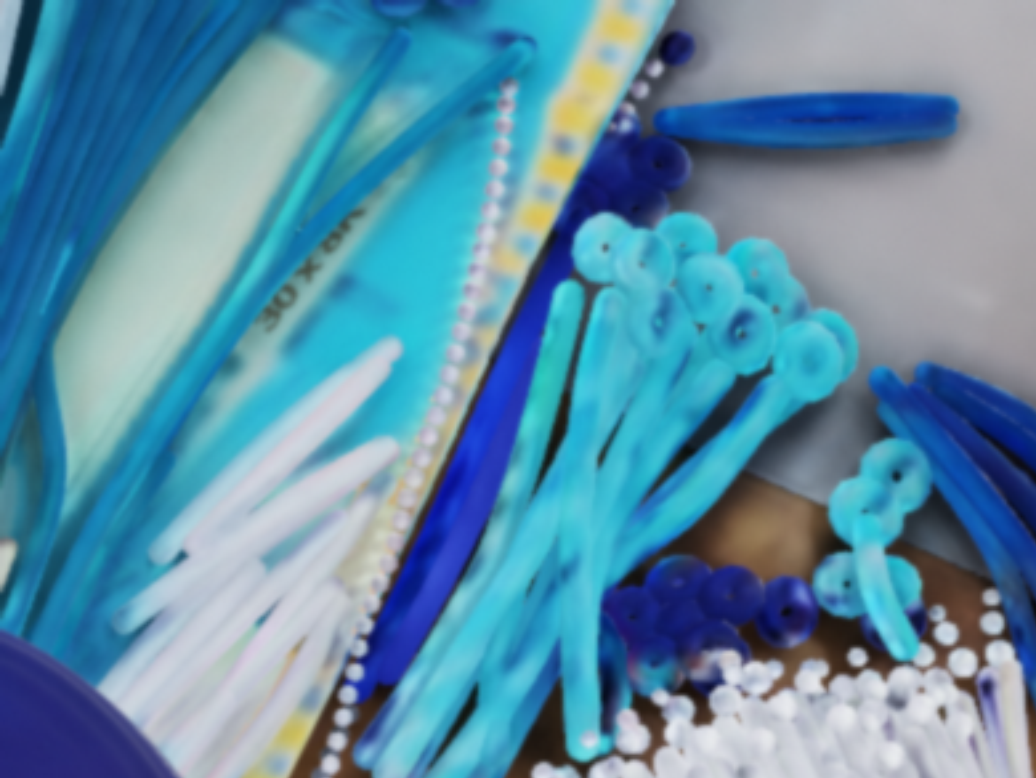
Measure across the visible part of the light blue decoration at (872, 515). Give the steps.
Physical span ≈ 4.4 cm
Opposite edges: (868, 639), (875, 443)
Span in pixels = √((875 - 868)² + (639 - 443)²) = 196 px
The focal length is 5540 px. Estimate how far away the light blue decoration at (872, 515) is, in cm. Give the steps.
Depth = focal length · physical span / span in pixels = 5540 · 4.4 / 196 = 124.4 cm
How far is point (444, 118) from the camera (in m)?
1.231
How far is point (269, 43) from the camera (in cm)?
124.0
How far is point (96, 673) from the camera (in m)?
1.208
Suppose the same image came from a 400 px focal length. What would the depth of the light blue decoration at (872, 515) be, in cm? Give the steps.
Depth = focal length · physical span / span in pixels = 400 · 4.4 / 196 = 9.0 cm
